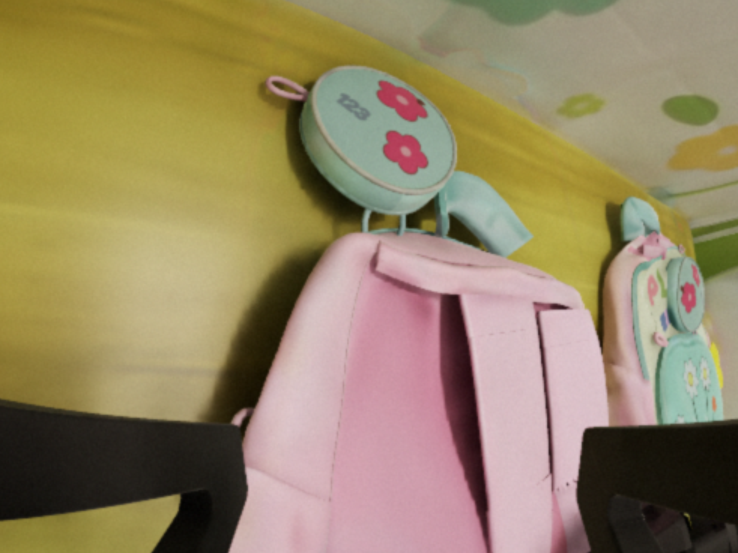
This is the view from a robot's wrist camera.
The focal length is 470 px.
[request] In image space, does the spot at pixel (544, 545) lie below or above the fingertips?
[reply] below
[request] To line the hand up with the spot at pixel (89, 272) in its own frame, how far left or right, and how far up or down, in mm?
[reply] left: 132mm / up: 28mm
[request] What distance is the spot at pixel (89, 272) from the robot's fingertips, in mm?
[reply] 158mm
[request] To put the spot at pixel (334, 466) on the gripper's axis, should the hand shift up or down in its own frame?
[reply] down
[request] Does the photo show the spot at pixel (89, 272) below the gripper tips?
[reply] no
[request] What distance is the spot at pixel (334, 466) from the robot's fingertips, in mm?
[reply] 108mm
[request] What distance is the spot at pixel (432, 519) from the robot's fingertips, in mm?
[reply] 136mm
